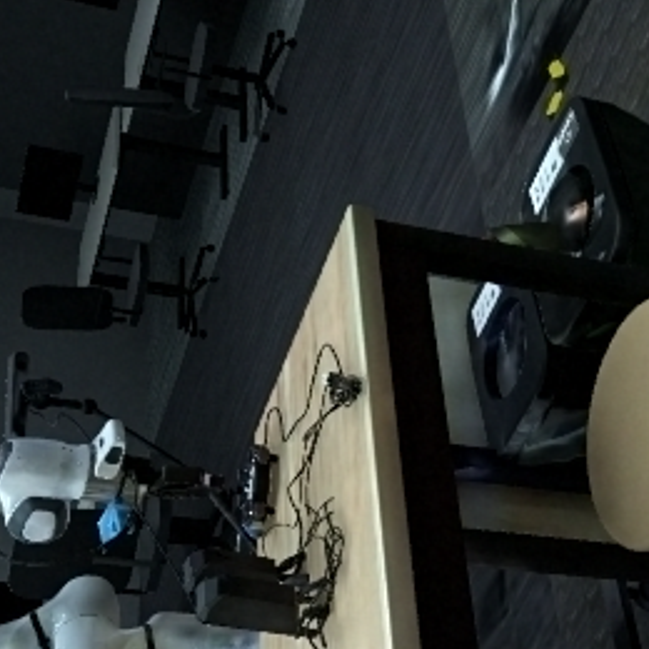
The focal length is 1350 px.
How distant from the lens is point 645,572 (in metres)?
2.546

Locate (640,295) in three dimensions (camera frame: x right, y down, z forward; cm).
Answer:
(51.0, -4.7, 213.7)

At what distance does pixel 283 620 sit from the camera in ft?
6.013

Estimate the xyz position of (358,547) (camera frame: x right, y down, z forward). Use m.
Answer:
(0.044, 0.289, 1.739)

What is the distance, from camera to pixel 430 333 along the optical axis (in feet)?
6.310

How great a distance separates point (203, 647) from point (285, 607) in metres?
0.592

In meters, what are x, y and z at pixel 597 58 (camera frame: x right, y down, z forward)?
(0.736, -0.717, 3.594)

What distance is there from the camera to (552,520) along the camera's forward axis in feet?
8.254

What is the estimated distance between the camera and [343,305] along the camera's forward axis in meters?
1.990

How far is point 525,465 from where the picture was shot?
99.05 inches

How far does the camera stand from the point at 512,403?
97.60 inches

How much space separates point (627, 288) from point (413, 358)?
446 millimetres

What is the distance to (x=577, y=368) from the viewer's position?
2369 mm

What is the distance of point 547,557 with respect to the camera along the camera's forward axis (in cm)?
249.2
